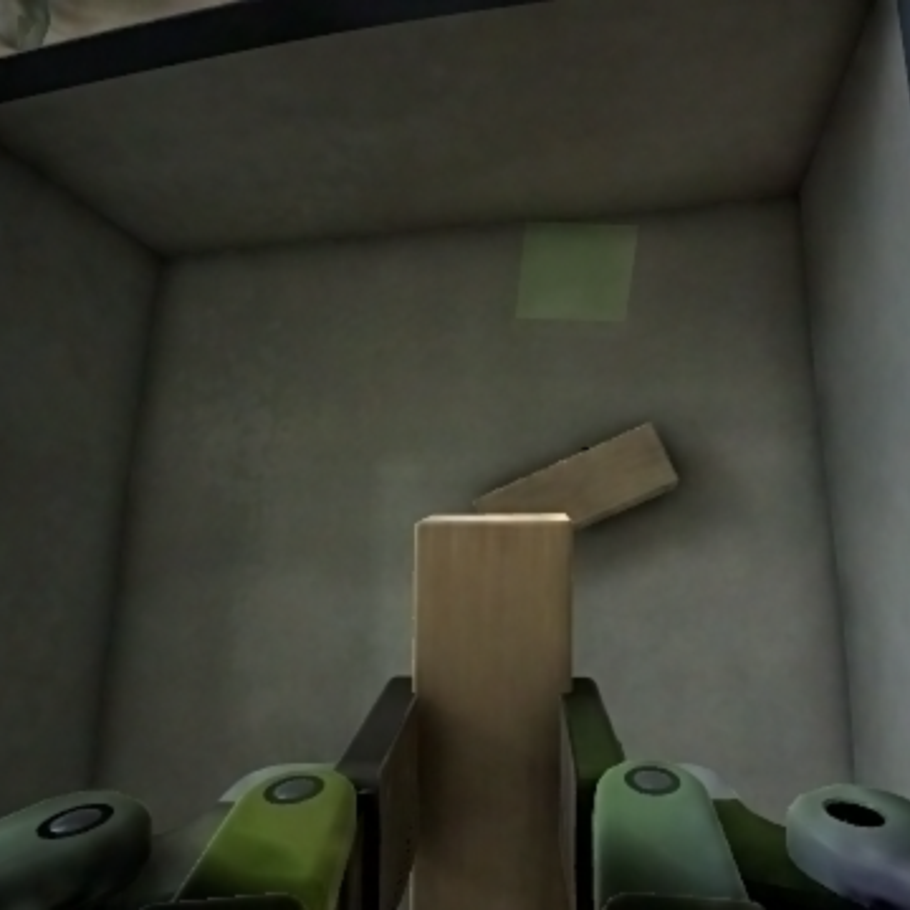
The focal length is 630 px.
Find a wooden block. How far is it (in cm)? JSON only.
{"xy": [582, 486], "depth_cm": 23.8}
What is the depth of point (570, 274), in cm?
27.5
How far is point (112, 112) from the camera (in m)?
0.224
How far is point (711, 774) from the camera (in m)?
0.078
